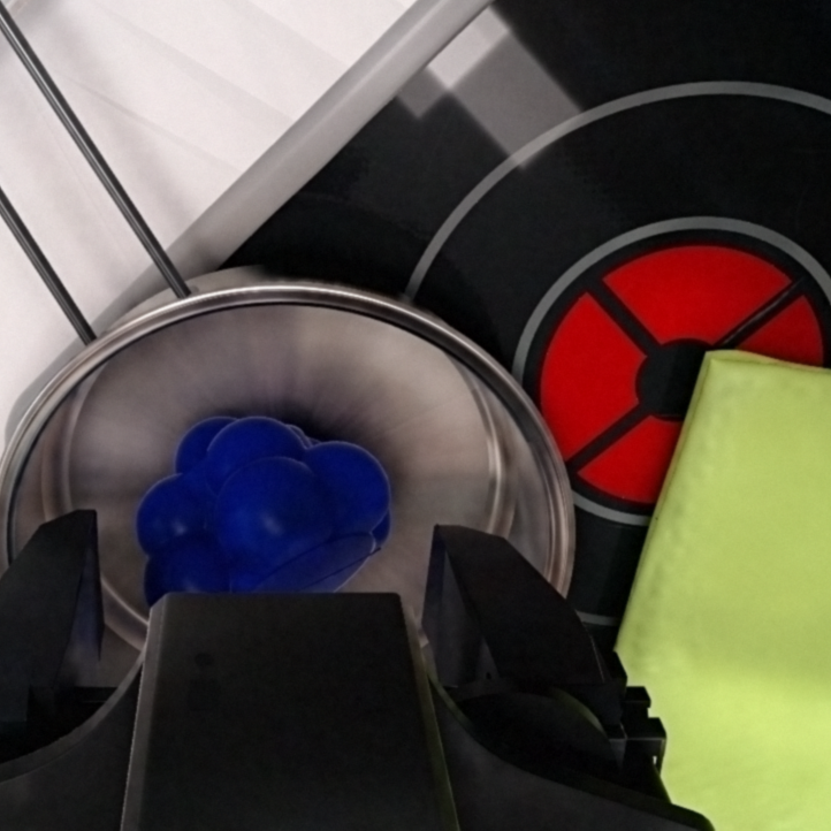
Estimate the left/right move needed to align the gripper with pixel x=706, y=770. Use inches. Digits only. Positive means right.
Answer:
3.5
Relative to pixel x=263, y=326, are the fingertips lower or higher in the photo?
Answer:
lower
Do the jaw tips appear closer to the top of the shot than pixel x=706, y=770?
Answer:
yes
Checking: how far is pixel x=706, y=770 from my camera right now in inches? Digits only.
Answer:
9.6
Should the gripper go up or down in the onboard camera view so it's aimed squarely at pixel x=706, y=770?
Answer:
down
